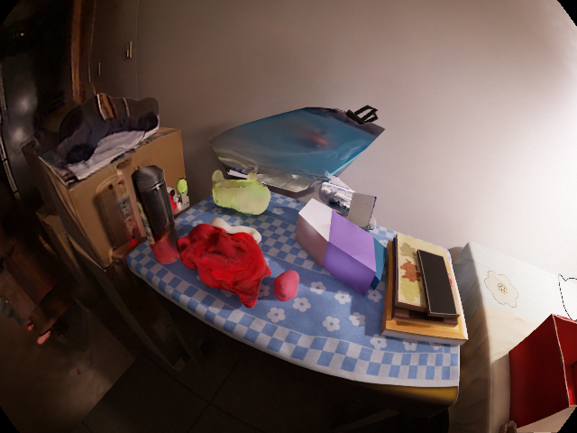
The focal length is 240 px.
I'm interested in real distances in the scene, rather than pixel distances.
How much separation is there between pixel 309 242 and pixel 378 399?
0.329m

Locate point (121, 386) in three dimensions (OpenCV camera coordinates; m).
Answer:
(-0.737, 0.749, 0.671)

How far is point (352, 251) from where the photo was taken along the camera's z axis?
0.417 metres

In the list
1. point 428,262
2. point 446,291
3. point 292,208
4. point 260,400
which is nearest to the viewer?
point 446,291

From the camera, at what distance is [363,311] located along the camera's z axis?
391mm

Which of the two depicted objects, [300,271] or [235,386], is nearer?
[300,271]

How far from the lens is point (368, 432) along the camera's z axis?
2.119ft

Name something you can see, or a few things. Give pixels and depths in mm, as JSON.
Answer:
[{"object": "dark rectangular slab", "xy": [431, 320], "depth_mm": 331}, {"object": "yellow rectangular slab", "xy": [400, 332], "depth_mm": 333}, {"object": "long dark block", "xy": [438, 302], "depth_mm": 336}, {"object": "purple angular block", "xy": [343, 253], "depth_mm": 419}, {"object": "cream book", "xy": [415, 299], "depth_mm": 352}]

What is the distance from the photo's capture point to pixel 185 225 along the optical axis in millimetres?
543

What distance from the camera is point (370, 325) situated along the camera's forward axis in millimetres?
367

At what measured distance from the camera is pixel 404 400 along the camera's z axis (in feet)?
0.856

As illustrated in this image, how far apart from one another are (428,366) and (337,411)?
710 millimetres

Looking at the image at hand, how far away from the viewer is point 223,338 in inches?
14.88

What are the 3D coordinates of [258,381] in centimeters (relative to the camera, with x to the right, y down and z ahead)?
(-12.8, 69.8, 83.7)

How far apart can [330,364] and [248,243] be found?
0.230 metres

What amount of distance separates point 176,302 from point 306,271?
0.857 ft

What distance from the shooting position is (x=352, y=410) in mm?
735

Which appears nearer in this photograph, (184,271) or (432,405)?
(432,405)
